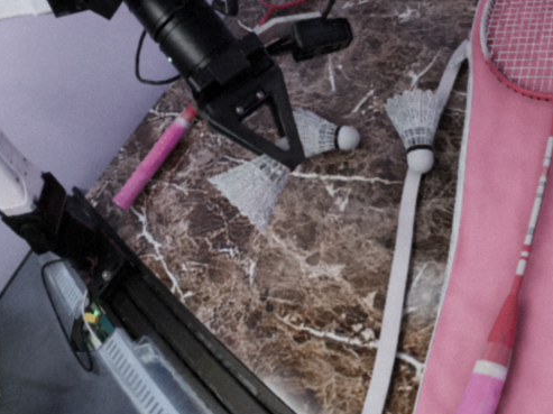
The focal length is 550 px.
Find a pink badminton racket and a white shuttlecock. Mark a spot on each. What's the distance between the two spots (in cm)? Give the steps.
Pink badminton racket: at (475, 396), depth ≈ 33.0 cm
White shuttlecock: at (266, 210), depth ≈ 42.9 cm
Offset across the image ≈ 18.7 cm
Depth offset = 42.9 - 33.0 = 9.9 cm
Total distance = √(offset across the image² + depth offset²) = √(18.7² + 9.9²) = 21.2 cm
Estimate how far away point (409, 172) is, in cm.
53.9
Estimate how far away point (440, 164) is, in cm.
52.6
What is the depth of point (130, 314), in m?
0.672
